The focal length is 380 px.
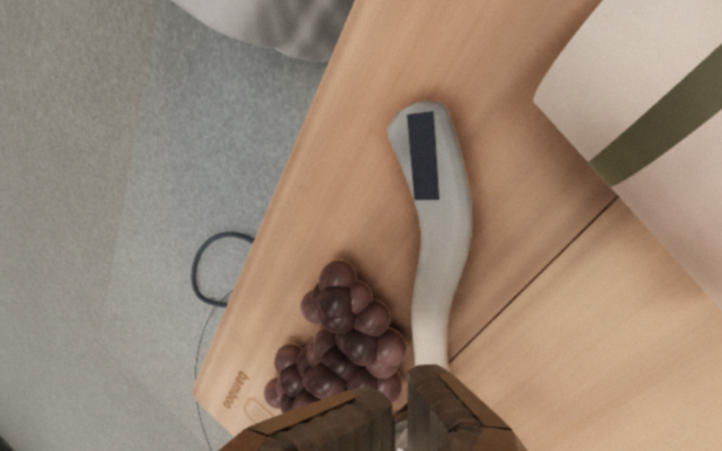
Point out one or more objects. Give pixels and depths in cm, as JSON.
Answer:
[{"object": "white brush", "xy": [441, 269], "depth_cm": 18.9}]

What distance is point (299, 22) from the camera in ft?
1.660

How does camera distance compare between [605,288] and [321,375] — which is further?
[321,375]

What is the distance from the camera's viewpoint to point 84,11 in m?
0.888

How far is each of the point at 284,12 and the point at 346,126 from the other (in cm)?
35.3

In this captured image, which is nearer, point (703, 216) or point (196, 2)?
point (703, 216)

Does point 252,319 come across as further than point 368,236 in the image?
Yes

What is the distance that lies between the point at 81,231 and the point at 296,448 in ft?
4.705

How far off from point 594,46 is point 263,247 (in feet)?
0.701

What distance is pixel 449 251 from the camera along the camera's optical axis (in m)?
0.185

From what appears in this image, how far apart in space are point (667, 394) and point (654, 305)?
47 millimetres

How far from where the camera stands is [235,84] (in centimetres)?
77.4

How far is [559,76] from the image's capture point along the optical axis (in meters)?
0.110

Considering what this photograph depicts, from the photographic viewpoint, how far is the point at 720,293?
0.107m

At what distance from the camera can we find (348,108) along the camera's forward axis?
0.199 meters

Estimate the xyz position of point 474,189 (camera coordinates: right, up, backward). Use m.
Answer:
(0.055, 0.017, -0.185)

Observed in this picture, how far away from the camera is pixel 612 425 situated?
0.195 metres

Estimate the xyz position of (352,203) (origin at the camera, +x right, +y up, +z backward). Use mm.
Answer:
(-5, 12, -218)
